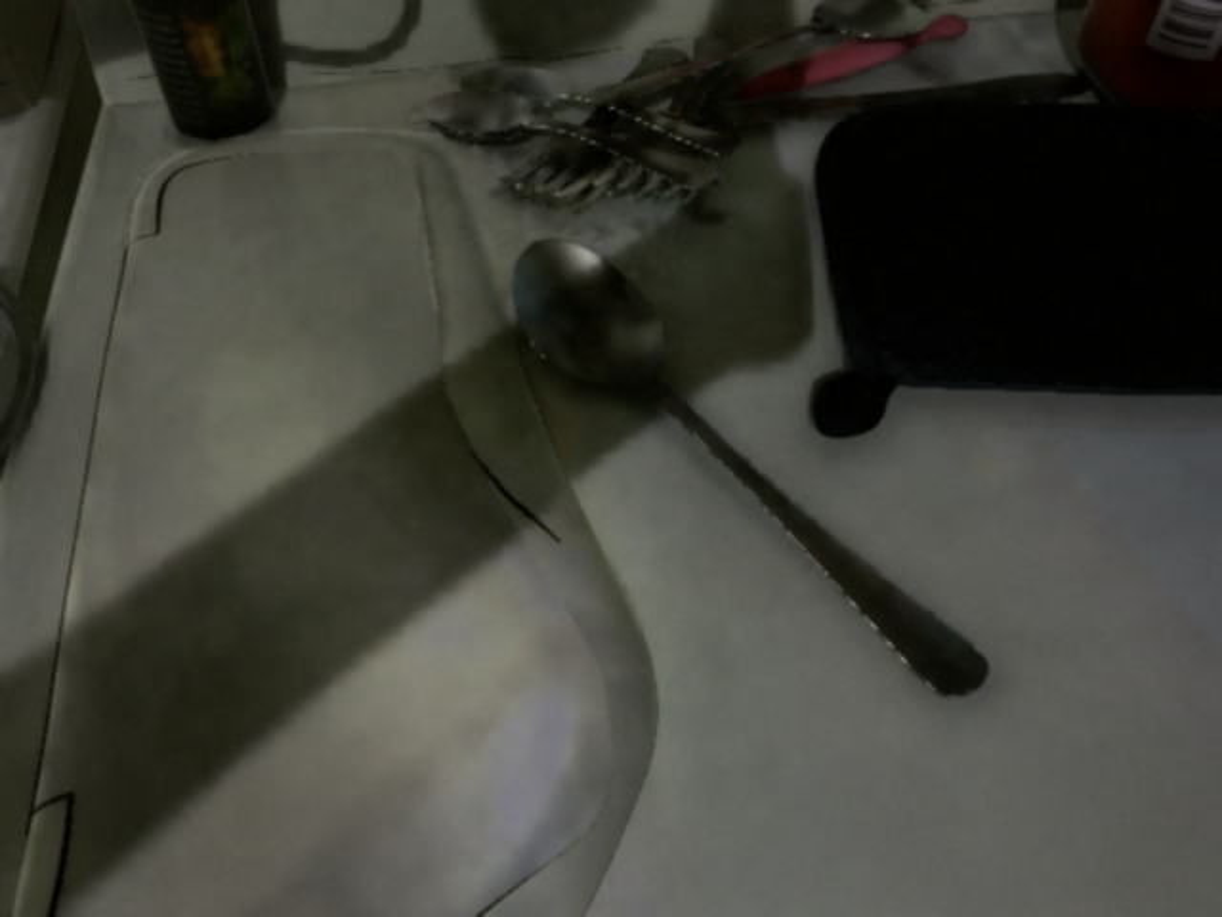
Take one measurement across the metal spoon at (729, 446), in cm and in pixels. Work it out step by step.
Real span ≈ 17.9 cm
Opposite edges: (517, 257), (987, 675)
Span in pixels = sqrt((987 - 517)^2 + (675 - 257)^2) = 629 px
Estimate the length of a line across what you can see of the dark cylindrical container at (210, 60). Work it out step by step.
Real span ≈ 4.0 cm
Opposite edges: (156, 75), (259, 48)
Span in pixels = sqrt((259 - 156)^2 + (75 - 48)^2) = 106 px
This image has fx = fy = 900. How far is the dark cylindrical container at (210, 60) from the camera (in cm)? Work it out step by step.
Depth = focal length * real span / span in pixels = 900 * 4.0 / 106 = 34.0 cm
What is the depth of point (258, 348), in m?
0.277
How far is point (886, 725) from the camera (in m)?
0.206
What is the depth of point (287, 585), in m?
0.216
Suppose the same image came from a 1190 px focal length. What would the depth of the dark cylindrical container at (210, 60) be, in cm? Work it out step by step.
Depth = focal length * real span / span in pixels = 1190 * 4.0 / 106 = 44.9 cm
